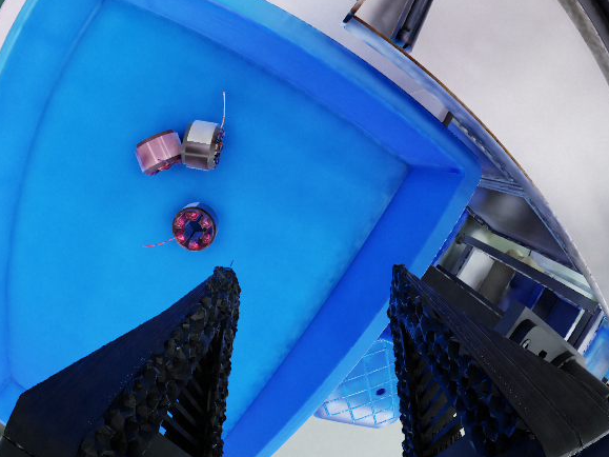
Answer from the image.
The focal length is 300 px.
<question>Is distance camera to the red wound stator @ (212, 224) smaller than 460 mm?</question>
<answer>Yes.</answer>
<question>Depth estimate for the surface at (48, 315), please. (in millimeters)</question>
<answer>236 mm from the camera.</answer>
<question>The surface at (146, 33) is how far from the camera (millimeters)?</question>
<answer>187 mm.</answer>
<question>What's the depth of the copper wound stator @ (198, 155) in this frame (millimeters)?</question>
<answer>Close to 191 mm.</answer>
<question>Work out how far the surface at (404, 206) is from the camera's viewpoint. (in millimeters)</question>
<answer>That's 233 mm.</answer>
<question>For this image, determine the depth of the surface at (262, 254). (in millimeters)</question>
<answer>Roughly 253 mm from the viewpoint.</answer>
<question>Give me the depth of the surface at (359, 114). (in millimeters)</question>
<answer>Roughly 206 mm.</answer>
